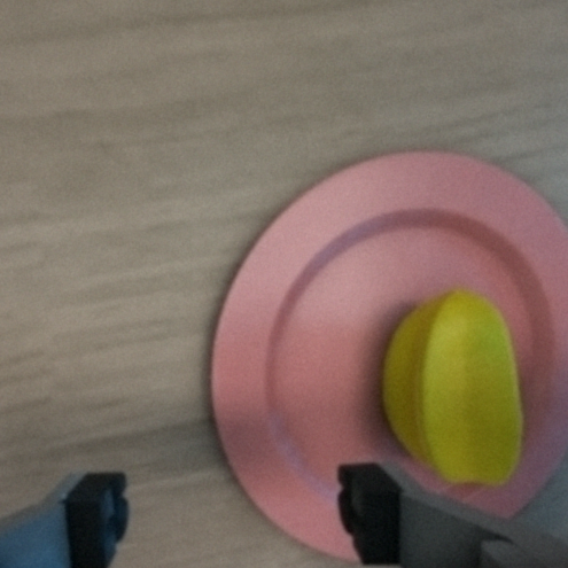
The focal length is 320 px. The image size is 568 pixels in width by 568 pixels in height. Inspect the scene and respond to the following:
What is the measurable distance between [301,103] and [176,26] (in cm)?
7.4

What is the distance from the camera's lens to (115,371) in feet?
0.512

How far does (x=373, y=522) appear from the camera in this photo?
6.7 cm

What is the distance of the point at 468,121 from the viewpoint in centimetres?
23.5

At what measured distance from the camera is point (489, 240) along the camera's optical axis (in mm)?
224

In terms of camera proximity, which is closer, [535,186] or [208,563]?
[208,563]

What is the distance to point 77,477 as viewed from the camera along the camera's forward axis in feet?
0.213

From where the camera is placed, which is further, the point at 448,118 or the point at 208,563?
the point at 448,118

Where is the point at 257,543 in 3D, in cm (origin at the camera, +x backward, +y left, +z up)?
(-17.3, 1.8, -16.8)

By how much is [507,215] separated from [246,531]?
9.68 inches

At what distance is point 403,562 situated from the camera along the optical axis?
66 millimetres

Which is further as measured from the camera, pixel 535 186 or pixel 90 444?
pixel 535 186

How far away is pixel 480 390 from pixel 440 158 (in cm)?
12.5

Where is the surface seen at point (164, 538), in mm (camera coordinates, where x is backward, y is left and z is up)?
(-155, 73, -157)

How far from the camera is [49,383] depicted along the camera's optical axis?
14.4 cm

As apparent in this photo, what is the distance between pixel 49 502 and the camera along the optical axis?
0.054m

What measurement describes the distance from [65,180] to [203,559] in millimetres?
234
